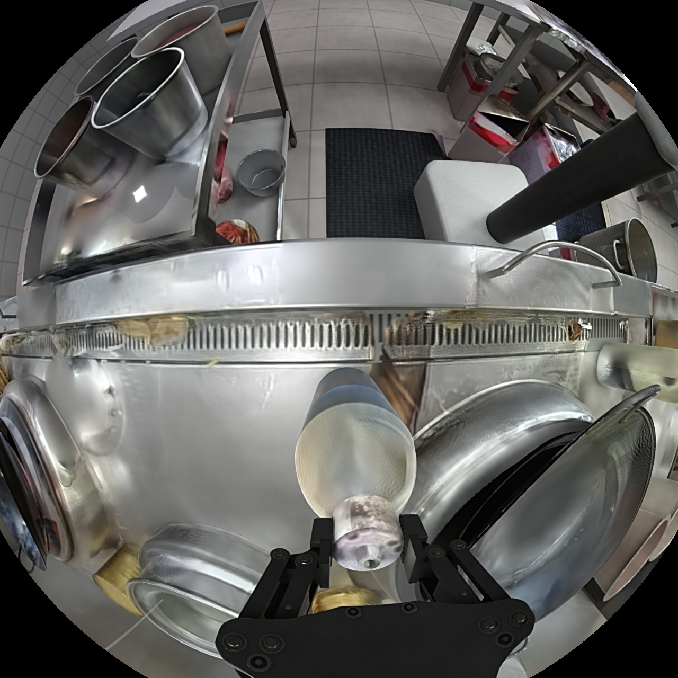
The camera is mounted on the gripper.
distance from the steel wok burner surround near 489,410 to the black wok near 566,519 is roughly 0.305 metres
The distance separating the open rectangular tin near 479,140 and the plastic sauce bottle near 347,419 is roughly 1.236 metres.
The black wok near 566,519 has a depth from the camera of 0.279 metres.
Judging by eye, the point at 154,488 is 0.380 metres from the camera.
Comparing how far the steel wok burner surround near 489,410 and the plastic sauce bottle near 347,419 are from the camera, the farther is the steel wok burner surround.
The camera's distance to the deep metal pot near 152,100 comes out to 0.196 metres.
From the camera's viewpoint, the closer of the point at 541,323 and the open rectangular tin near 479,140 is the point at 541,323.
